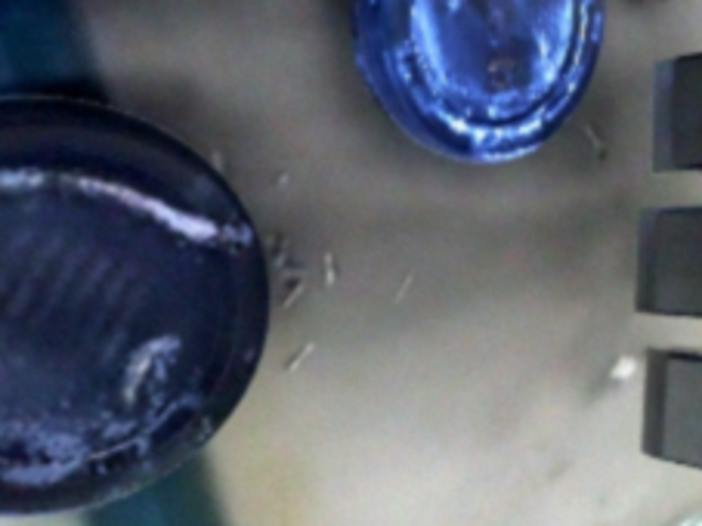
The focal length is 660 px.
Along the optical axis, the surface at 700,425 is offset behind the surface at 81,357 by 0.05 m.
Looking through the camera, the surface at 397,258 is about 0.16 m away.
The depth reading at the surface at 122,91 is 0.13 m.
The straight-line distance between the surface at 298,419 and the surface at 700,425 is 0.10 m.
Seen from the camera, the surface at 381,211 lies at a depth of 0.16 m.
